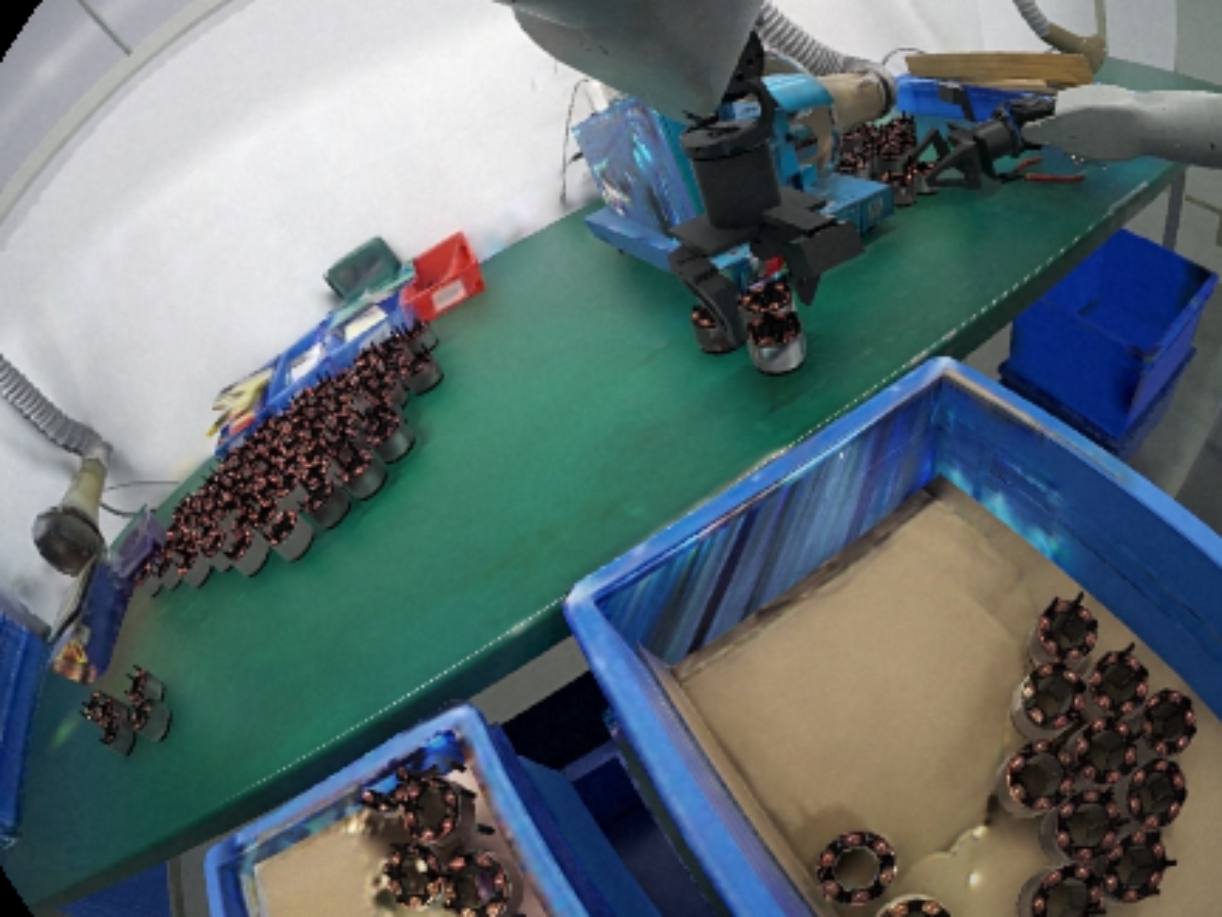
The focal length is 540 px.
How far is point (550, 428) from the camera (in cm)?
49.6
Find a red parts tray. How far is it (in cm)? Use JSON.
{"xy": [431, 295], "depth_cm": 78.6}
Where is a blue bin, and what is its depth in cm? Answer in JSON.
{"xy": [586, 909], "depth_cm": 21.2}
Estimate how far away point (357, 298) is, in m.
0.808
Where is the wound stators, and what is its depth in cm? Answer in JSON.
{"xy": [451, 881], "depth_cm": 24.1}
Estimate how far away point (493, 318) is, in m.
0.725
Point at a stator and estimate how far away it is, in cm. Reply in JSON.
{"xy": [782, 349], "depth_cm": 42.6}
